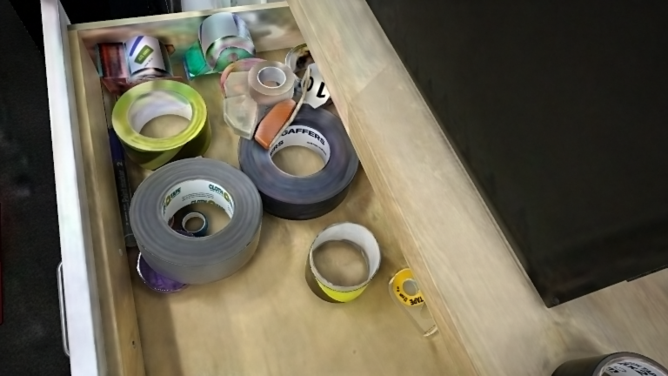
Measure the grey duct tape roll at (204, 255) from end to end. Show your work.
Physical span ≈ 13.7 cm
Edges: (129, 221), (261, 221)
Span in pixels = 261 − 129 = 132 px
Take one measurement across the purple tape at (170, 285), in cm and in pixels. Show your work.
Physical span ≈ 5.6 cm
Edges: (136, 264), (179, 291)
Span in pixels = √((179 − 136)² + (291 − 264)²) = 51 px
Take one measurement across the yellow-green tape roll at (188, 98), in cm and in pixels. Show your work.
Physical span ≈ 11.1 cm
Edges: (118, 136), (206, 108)
Span in pixels = √((206 − 118)² + (136 − 108)²) = 92 px
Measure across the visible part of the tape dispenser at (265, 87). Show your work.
Physical span ≈ 9.0 cm
Edges: (250, 69), (293, 120)
Span in pixels = √((293 − 250)² + (120 − 69)²) = 67 px
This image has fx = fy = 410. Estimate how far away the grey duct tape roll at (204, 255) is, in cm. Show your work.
Depth = focal length × physical span ÷ span in pixels = 410 × 13.7 ÷ 132 = 42.6 cm
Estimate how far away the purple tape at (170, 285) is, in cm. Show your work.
Depth = focal length × physical span ÷ span in pixels = 410 × 5.6 ÷ 51 = 45.0 cm
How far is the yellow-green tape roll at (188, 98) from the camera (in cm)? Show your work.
Depth = focal length × physical span ÷ span in pixels = 410 × 11.1 ÷ 92 = 49.5 cm
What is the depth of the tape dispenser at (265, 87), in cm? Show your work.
Depth = focal length × physical span ÷ span in pixels = 410 × 9.0 ÷ 67 = 55.1 cm
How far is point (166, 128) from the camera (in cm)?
56.9
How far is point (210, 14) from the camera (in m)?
0.58
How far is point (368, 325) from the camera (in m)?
0.48
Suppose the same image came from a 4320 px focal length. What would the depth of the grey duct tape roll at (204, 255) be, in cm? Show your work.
Depth = focal length × physical span ÷ span in pixels = 4320 × 13.7 ÷ 132 = 448.4 cm
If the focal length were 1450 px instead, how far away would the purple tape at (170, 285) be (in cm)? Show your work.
Depth = focal length × physical span ÷ span in pixels = 1450 × 5.6 ÷ 51 = 159.2 cm
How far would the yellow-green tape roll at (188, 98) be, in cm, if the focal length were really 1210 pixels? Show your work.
Depth = focal length × physical span ÷ span in pixels = 1210 × 11.1 ÷ 92 = 146.0 cm
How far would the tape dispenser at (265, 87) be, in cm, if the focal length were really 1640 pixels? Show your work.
Depth = focal length × physical span ÷ span in pixels = 1640 × 9.0 ÷ 67 = 220.3 cm
